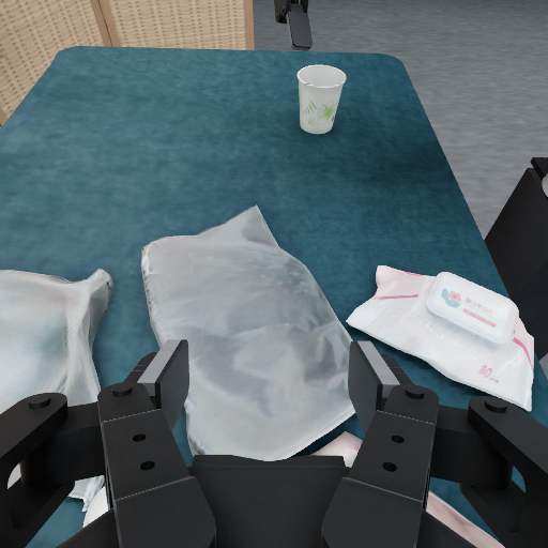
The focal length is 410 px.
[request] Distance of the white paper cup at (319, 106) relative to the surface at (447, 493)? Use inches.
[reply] 20.4 inches
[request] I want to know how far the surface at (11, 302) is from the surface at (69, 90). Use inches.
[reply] 20.4 inches
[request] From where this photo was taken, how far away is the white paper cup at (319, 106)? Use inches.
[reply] 24.0 inches
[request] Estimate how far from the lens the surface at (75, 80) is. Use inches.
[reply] 29.5 inches
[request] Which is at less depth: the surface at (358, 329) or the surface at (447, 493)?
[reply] the surface at (447, 493)
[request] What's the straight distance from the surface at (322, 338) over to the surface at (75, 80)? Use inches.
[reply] 27.6 inches
